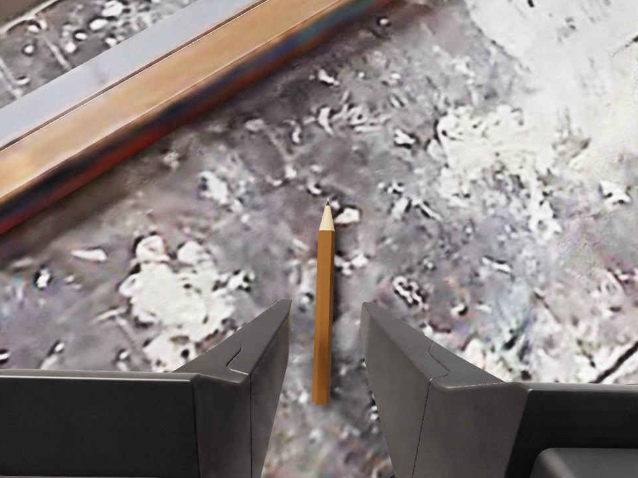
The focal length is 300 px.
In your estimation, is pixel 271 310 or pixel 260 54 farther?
pixel 260 54

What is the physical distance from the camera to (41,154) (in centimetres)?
11.4

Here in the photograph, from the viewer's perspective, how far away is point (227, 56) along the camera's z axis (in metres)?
0.120

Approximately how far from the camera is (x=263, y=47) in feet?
0.401

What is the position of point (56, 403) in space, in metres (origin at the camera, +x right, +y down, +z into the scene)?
(-0.030, 0.019, 0.035)

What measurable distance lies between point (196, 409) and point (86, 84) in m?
0.136

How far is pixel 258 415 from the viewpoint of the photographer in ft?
0.216

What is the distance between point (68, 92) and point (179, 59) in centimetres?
4.3

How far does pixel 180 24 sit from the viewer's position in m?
0.121

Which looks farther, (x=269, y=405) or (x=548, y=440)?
(x=269, y=405)

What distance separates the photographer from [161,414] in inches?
1.42

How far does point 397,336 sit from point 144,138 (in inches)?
4.98

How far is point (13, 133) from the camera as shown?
0.114 meters

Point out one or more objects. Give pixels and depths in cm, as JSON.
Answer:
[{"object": "pencil", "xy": [329, 245], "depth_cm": 12.6}]

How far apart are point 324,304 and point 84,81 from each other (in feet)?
0.420

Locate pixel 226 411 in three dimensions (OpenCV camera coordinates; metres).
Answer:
(-0.014, 0.027, 0.047)

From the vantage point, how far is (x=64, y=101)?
4.57 inches
